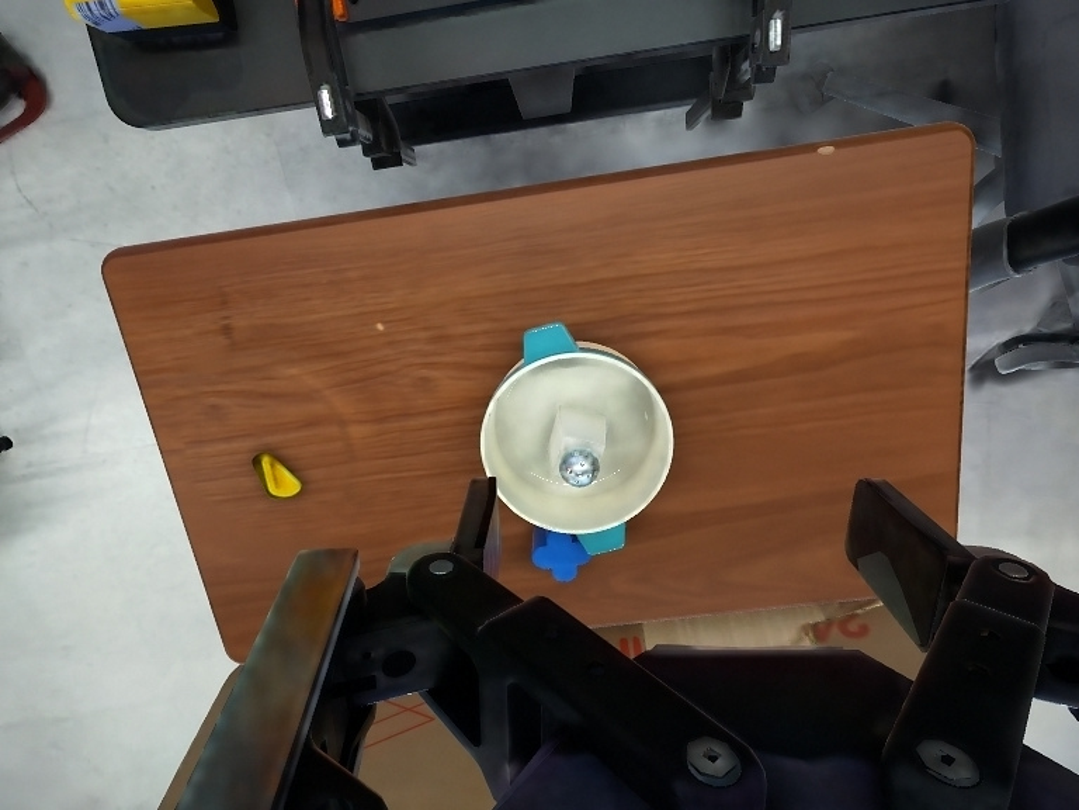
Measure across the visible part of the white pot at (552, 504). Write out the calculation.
Real span ≈ 12.9 cm
Edges: (532, 524), (621, 354)
Apparent span = √((621 − 532)² + (524 − 354)²) = 192 px
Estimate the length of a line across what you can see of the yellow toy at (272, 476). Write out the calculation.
Real span ≈ 4.1 cm
Edges: (253, 457), (292, 496)
Apparent span = √((292 − 253)² + (496 − 457)²) = 55 px
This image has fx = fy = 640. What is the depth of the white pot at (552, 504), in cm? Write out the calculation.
Depth = focal length × real span ÷ apparent span = 640 × 12.9 ÷ 192 = 43.0 cm
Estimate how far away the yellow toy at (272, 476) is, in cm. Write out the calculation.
Depth = focal length × real span ÷ apparent span = 640 × 4.1 ÷ 55 = 47.7 cm
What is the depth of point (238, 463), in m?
0.487
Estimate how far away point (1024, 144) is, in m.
0.624
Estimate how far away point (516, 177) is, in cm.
113.2
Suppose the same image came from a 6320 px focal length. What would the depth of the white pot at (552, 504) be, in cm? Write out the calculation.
Depth = focal length × real span ÷ apparent span = 6320 × 12.9 ÷ 192 = 424.6 cm
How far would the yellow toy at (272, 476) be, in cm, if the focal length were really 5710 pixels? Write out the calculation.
Depth = focal length × real span ÷ apparent span = 5710 × 4.1 ÷ 55 = 425.7 cm
